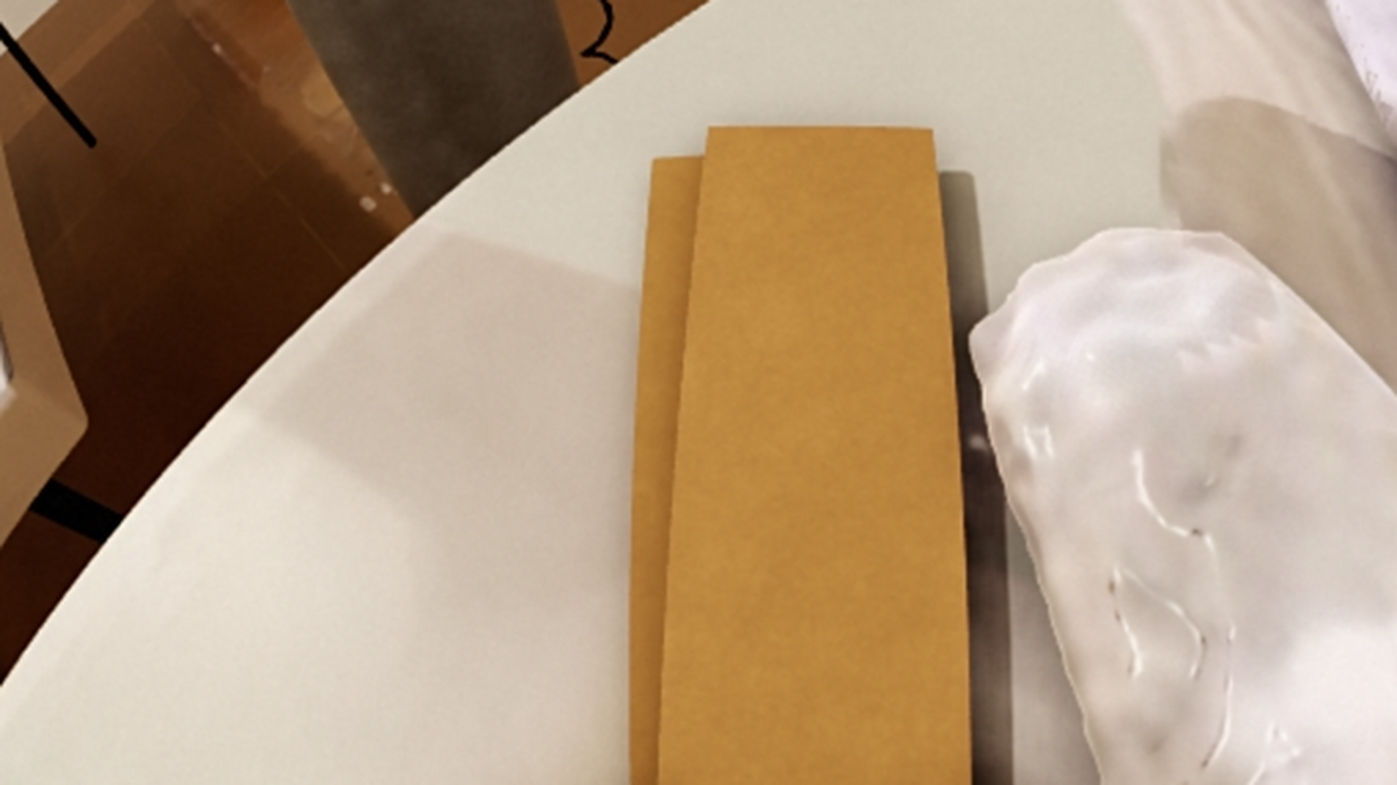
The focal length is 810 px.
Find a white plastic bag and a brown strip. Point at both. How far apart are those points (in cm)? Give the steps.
White plastic bag: at (1359, 640), depth ≈ 11.9 cm
Brown strip: at (758, 577), depth ≈ 17.0 cm
Offset in the image plane ≈ 11.0 cm
Depth offset = 17.0 - 11.9 = 5.1 cm
Total distance = sqrt(offset in the image plane^2 + depth offset^2) = sqrt(11.0^2 + 5.1^2) = 12.1 cm
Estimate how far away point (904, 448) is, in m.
0.182
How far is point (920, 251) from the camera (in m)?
0.203
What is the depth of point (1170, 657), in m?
0.134
